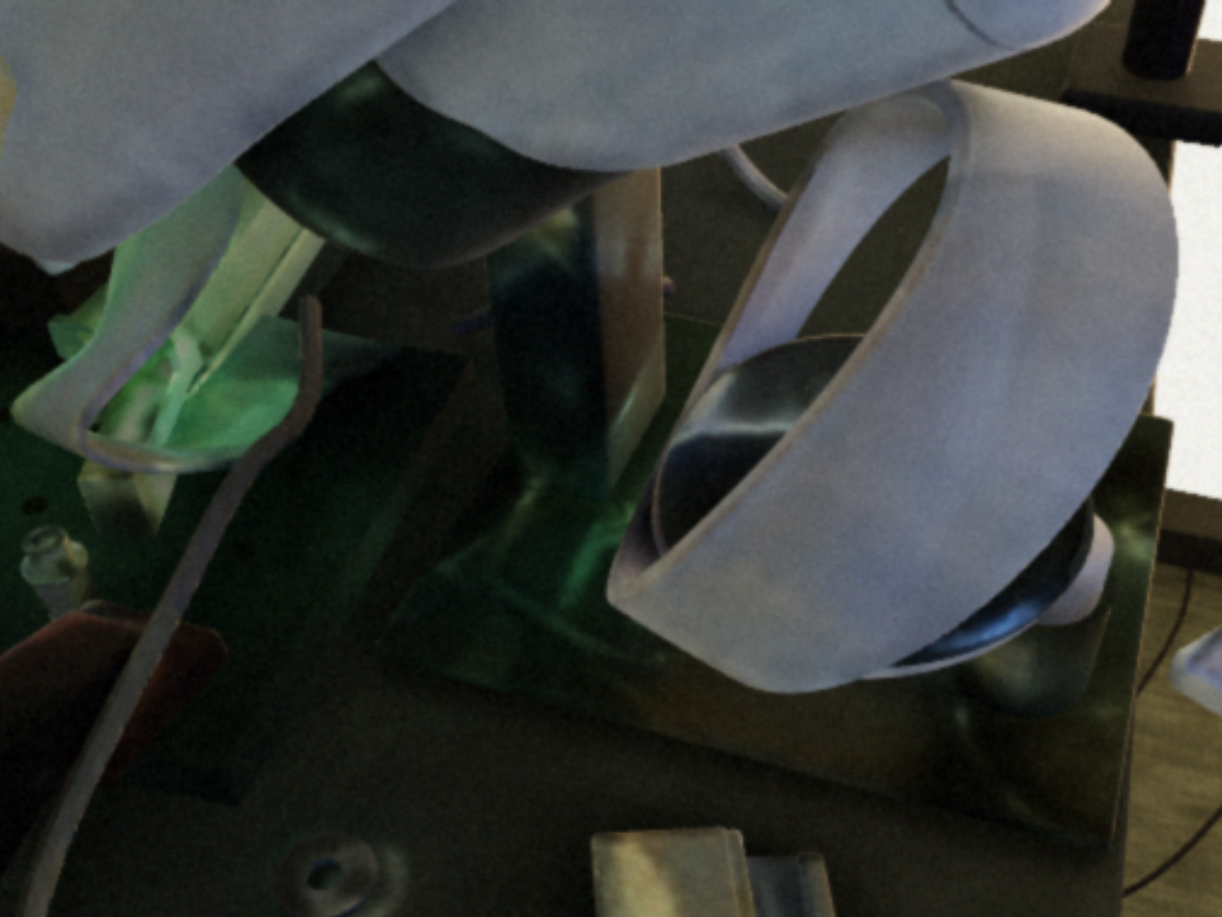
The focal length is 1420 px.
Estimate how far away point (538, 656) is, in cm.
29.9
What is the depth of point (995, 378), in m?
0.164
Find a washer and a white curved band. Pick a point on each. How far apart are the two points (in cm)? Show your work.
Washer: pixel (318, 908), depth ~ 25.8 cm
White curved band: pixel (862, 516), depth ~ 16.7 cm
Gap across the image ~ 11.3 cm
Depth gap = 25.8 - 16.7 = 9.1 cm
Total distance = sqrt(gap across the image**2 + depth gap**2) = sqrt(11.3**2 + 9.1**2) = 14.5 cm
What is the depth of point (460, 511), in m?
0.337
